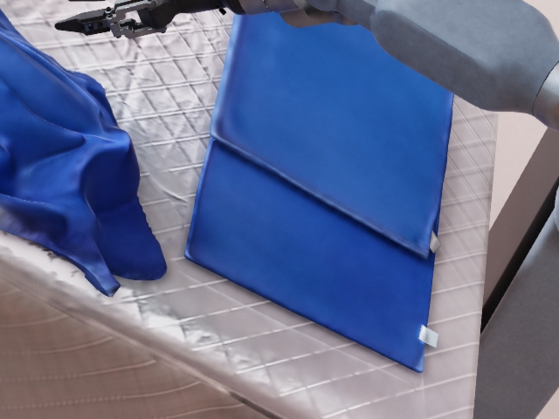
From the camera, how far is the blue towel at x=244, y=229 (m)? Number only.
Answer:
2.83
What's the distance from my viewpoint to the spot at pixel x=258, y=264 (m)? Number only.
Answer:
2.81
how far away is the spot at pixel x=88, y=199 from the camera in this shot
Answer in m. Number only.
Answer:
2.69
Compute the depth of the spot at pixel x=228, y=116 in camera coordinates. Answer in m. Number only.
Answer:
2.92
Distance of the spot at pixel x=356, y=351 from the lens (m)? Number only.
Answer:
2.81
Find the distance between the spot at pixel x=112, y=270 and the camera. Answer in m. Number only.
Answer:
2.68
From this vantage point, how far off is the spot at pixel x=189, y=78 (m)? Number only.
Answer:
2.95
